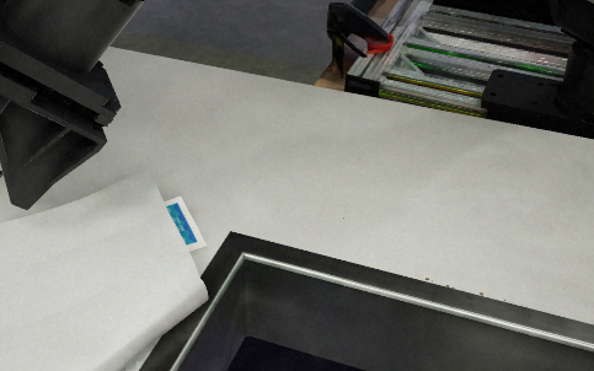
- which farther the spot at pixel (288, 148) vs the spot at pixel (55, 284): the spot at pixel (288, 148)
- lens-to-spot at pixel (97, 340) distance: 385 mm
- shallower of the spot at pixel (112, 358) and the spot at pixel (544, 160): the spot at pixel (112, 358)
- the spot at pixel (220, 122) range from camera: 584 mm
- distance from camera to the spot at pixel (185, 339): 406 mm
